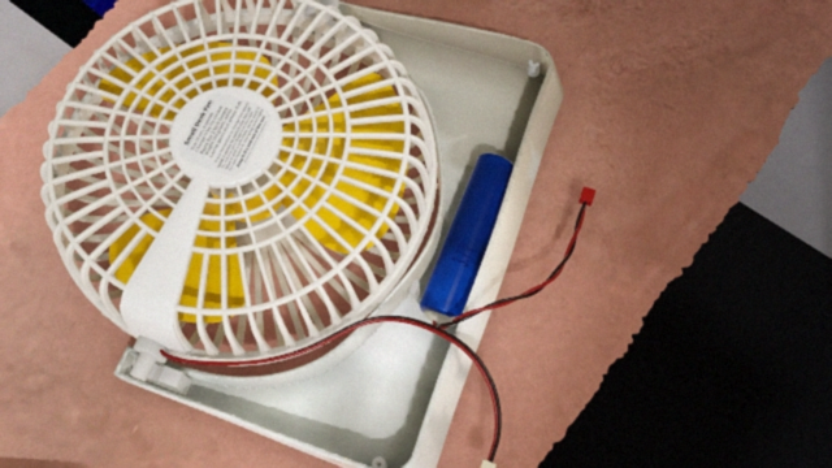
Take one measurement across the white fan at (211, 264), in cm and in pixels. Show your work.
Actual size ≈ 14.1 cm
Edges: (86, 296), (432, 209)
Apparent size = √((432 - 86)² + (296 - 209)²) = 357 px
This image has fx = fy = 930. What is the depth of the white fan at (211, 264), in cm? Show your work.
Depth = focal length · actual size / apparent size = 930 · 14.1 / 357 = 36.7 cm
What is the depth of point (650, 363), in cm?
113.4
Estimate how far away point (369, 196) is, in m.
0.385
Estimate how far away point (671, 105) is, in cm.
42.8
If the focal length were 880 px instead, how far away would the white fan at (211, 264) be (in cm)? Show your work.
Depth = focal length · actual size / apparent size = 880 · 14.1 / 357 = 34.8 cm
